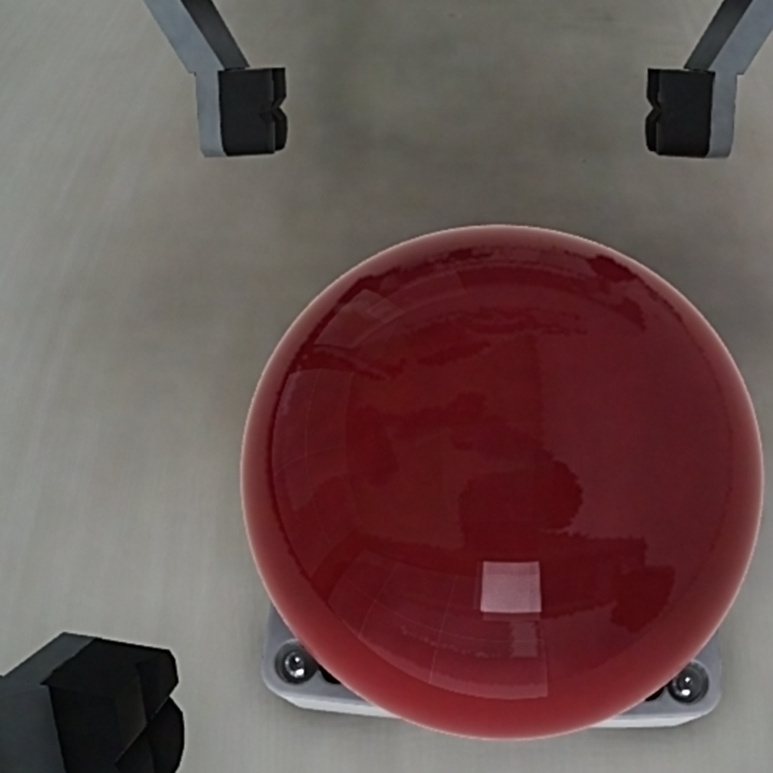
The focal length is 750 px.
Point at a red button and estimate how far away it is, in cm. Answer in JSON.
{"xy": [493, 386], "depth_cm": 9.6}
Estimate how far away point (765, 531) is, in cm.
15.8
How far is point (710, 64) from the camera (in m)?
0.136
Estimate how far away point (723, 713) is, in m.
0.135
